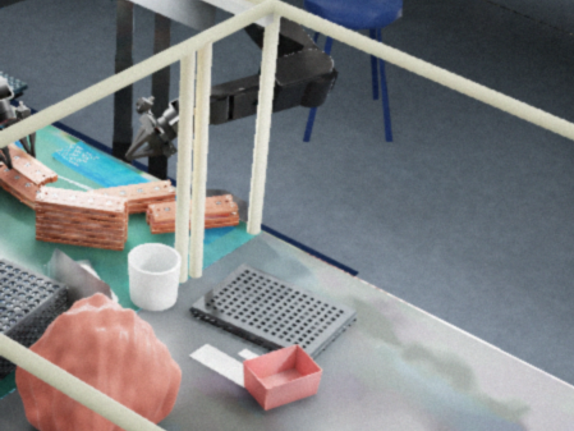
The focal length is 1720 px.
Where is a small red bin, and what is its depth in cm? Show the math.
Position in the image: (284, 367)
Endpoints: (245, 388), (318, 364)
Apparent span = √((318 - 245)² + (388 - 364)²) = 77 px
Actual span ≈ 15.2 cm
Depth = focal length × actual span / apparent span = 1720 × 15.2 / 77 = 339.5 cm
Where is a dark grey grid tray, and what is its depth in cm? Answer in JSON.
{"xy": [285, 308], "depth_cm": 359.8}
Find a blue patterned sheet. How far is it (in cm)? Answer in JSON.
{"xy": [73, 154], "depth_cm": 407.5}
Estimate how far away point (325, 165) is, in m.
5.575
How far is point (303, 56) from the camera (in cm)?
393.0
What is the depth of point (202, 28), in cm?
372.7
